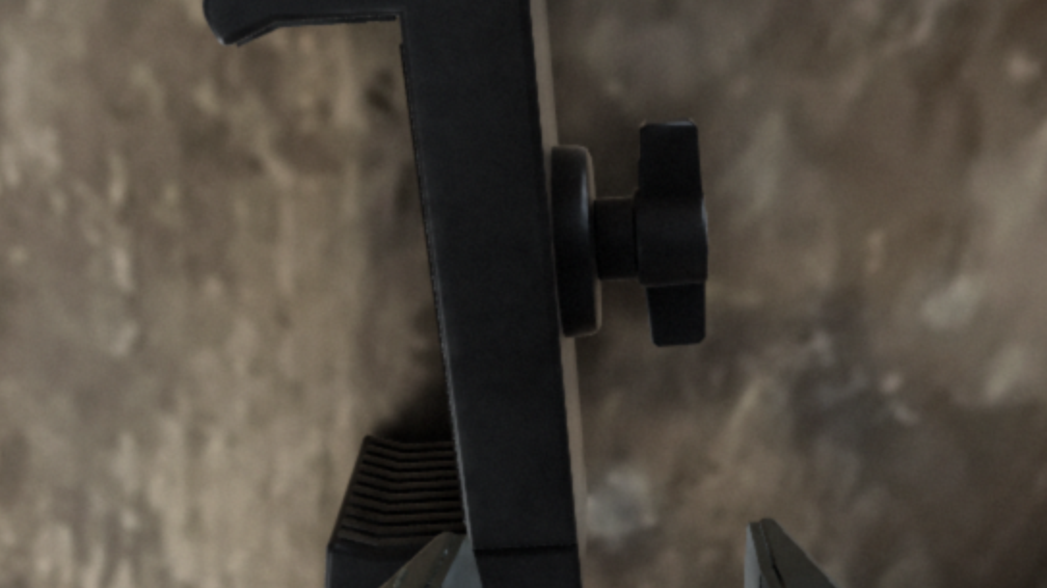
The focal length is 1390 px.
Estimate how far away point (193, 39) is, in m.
0.169
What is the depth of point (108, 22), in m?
0.167
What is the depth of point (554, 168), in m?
0.159
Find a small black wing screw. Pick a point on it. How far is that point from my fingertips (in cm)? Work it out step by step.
Where the fingertips would meet: at (602, 513), depth: about 14.0 cm
Small black wing screw: at (662, 226), depth: about 16.2 cm
Ahead = object depth - fingertip depth = 16.2 - 14.0 = 2.2 cm
Right of the fingertips: about 0.6 cm
Down from the fingertips: about -3.2 cm
Straight-line distance = sqrt(ahead^2 + right^2 + down^2) = sqrt(2.2^2 + 0.6^2 + (-3.2)^2) = 3.9 cm
